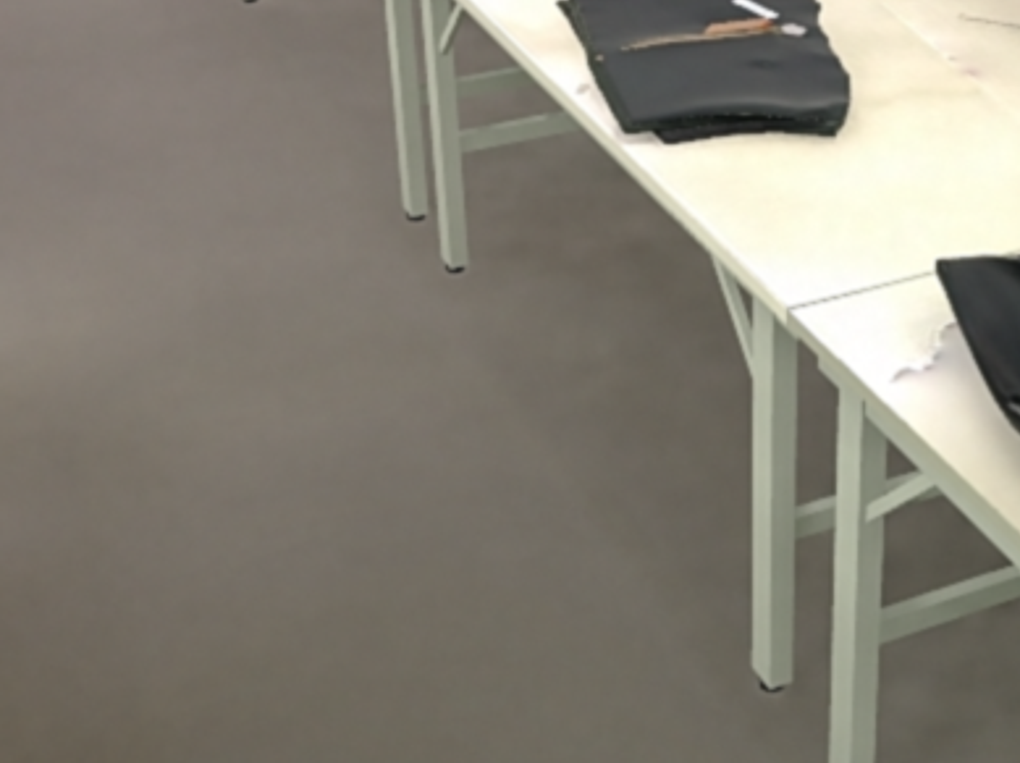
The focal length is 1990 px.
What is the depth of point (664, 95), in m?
3.222
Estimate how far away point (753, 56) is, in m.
3.346
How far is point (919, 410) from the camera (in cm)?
248.5
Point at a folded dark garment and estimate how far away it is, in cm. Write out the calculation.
Location: (664, 43)
Edges: (595, 47), (828, 41)
Size in pixels = √((828 - 595)² + (47 - 41)²) = 233 px
True size ≈ 39.8 cm
Distance from the camera = focal length × true size / size in pixels = 1990 × 39.8 / 233 = 339.9 cm
